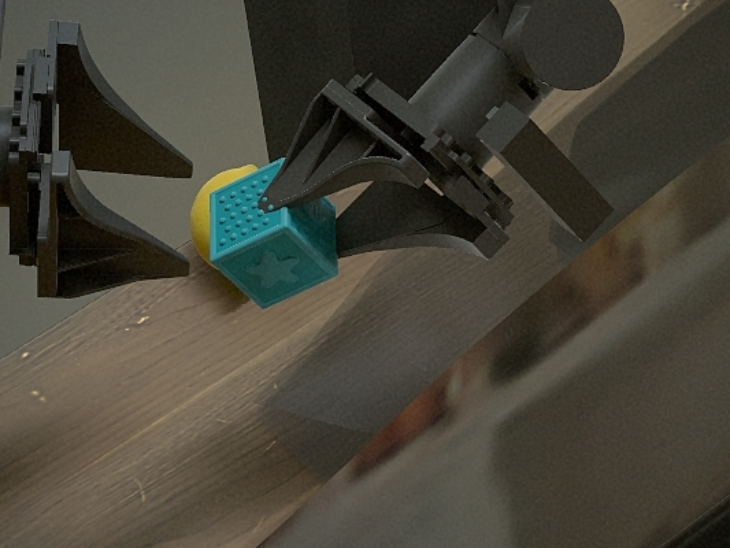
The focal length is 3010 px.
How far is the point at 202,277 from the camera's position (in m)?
1.938

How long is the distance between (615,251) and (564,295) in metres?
0.018

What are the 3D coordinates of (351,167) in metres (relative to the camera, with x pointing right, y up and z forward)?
(-0.008, 0.059, 1.675)

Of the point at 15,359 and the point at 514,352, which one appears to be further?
the point at 15,359

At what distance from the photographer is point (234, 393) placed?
187.1 cm

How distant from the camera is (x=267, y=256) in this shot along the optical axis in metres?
1.720

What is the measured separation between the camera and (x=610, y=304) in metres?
0.779

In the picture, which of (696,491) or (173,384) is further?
(173,384)

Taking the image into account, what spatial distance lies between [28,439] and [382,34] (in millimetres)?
505

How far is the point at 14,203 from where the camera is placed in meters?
1.667

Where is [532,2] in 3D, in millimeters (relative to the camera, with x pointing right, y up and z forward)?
(90, 146, 1618)

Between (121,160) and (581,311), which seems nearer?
(581,311)

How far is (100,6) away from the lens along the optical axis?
11.144ft

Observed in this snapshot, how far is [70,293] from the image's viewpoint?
1.690 m

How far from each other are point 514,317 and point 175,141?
2516 mm

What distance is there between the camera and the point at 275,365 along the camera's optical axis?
6.180ft

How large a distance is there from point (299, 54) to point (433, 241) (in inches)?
23.25
